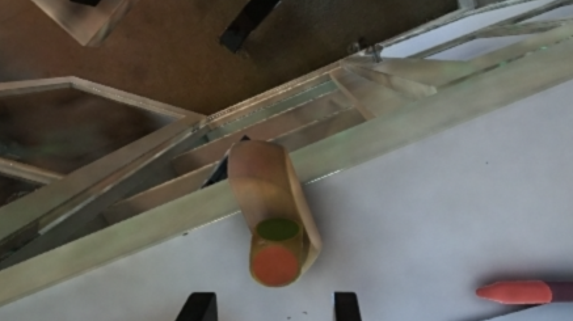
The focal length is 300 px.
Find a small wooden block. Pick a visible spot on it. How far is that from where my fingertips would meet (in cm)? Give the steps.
Where the fingertips would meet: at (275, 316), depth ≈ 9.5 cm
Small wooden block: at (281, 235), depth ≈ 11.3 cm
Ahead = object depth − fingertip depth = 11.3 − 9.5 = 1.8 cm
Right of the fingertips ≈ 0.0 cm
Down from the fingertips ≈ -1.9 cm
Straight-line distance = √(ahead² + right² + down²) = √(1.8² + 0.0² + (-1.9)²) = 2.6 cm
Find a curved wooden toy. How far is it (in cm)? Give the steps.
Pixel: (261, 173)
Opposite edges: (243, 217), (303, 194)
Size in pixels = √((303 − 243)² + (217 − 194)²) = 64 px
Actual size ≈ 2.9 cm
Depth = focal length × actual size / size in pixels = 300 × 2.9 / 64 = 13.6 cm
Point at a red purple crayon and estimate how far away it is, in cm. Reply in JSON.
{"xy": [548, 288], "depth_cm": 15.6}
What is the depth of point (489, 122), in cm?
14.2
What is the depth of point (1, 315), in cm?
16.4
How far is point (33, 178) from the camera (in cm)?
52.1
